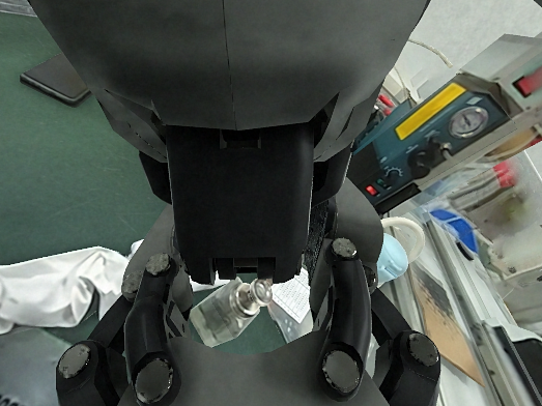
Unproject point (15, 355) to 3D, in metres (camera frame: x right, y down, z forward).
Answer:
(-0.212, 0.124, 0.200)

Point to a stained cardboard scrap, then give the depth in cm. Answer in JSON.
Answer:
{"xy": [432, 300], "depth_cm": 40.7}

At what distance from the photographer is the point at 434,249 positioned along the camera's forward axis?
0.589 metres

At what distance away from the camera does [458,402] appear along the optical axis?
0.316 meters

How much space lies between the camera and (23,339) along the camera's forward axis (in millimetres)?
207

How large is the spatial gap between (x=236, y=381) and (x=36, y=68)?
0.498 m

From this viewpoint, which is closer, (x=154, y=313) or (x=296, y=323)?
(x=154, y=313)

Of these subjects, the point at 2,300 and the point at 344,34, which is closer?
the point at 344,34

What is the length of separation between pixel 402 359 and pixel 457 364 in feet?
1.186

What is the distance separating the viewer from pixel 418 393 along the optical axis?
69 mm

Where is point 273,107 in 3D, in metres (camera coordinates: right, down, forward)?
(0.000, -0.010, 0.026)

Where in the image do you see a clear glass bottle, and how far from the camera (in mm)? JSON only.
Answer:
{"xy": [220, 329], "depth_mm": 273}

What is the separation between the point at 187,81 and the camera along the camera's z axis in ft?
0.071

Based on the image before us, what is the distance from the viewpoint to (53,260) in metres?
0.238

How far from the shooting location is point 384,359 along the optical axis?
0.081 m

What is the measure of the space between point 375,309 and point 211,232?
0.072 meters

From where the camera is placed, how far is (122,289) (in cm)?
8.3

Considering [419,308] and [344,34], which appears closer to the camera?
[344,34]
